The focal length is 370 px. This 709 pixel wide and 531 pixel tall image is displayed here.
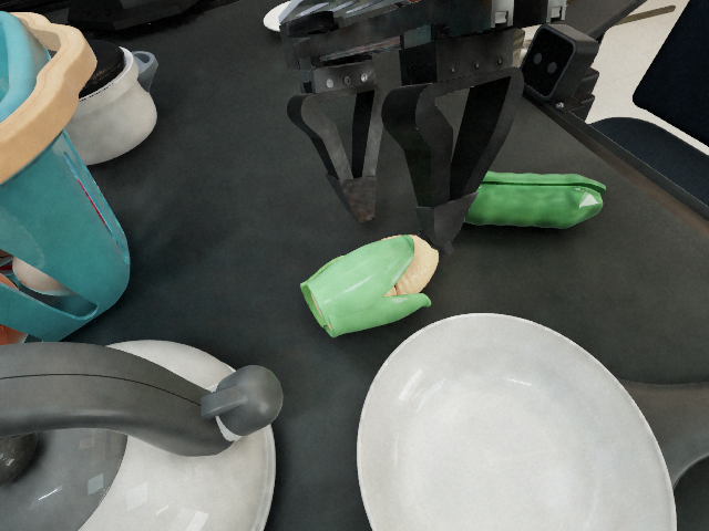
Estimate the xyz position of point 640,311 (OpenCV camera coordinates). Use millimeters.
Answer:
(156, 25, 203)

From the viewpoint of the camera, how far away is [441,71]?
0.403 ft

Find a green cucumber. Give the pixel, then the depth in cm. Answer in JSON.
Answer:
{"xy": [528, 193], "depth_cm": 22.1}

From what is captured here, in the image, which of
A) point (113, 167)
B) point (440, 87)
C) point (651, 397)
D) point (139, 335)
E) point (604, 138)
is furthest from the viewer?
point (113, 167)

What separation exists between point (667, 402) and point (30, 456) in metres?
0.223

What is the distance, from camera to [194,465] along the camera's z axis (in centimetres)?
12.9

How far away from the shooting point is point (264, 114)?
35.8cm

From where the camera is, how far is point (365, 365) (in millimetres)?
201

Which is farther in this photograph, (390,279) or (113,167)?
(113,167)

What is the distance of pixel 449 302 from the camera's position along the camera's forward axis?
0.218m

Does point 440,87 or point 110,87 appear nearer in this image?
point 440,87

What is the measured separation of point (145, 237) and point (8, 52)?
0.430 ft

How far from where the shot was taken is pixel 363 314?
0.186 metres

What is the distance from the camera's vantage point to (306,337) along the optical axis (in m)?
0.214

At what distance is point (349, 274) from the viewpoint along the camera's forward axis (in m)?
0.184

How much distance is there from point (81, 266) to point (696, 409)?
0.942 ft

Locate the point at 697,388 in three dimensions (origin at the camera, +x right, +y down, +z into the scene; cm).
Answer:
(13.9, 5.0, 15.1)

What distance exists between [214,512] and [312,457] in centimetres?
5.6
